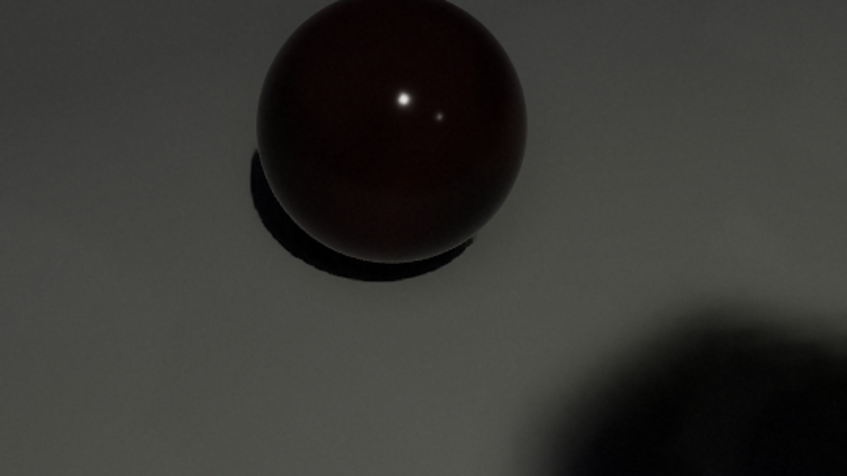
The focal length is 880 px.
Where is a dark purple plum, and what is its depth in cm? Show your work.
Pixel: (403, 106)
Edge pixels: (256, 125), (528, 125)
Span in pixels = 528 − 256 = 272 px
Real span ≈ 4.8 cm
Distance = focal length × real span ÷ span in pixels = 880 × 4.8 ÷ 272 = 15.5 cm
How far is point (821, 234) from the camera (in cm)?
18.0
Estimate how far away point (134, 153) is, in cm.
19.9
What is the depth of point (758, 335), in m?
0.164
